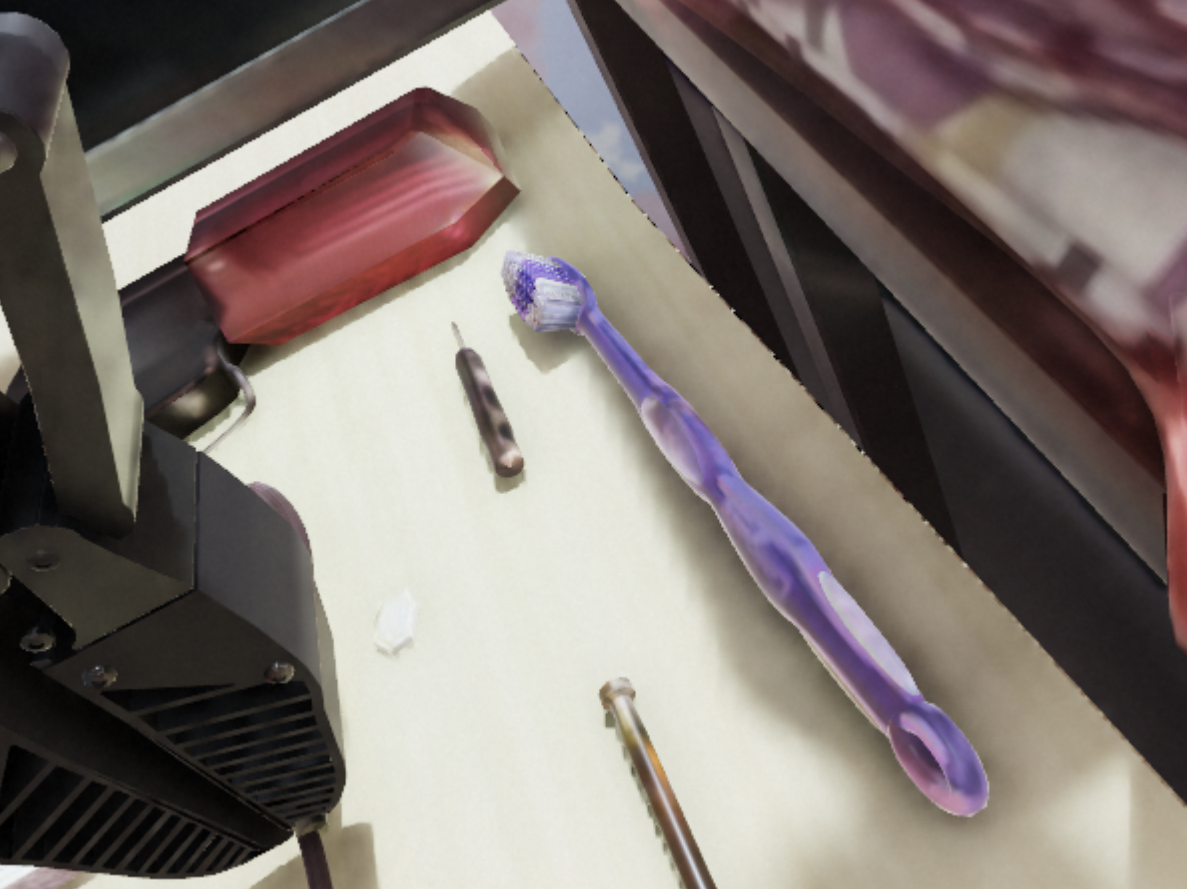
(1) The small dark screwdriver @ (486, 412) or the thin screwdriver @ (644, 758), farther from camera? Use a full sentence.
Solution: For the small dark screwdriver @ (486, 412) versus the thin screwdriver @ (644, 758), the deeper object is the small dark screwdriver.
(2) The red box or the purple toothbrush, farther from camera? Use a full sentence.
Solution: For the red box versus the purple toothbrush, the deeper object is the red box.
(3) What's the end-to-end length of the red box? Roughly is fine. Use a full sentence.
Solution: The real-world length of the red box comes to approximately 10cm.
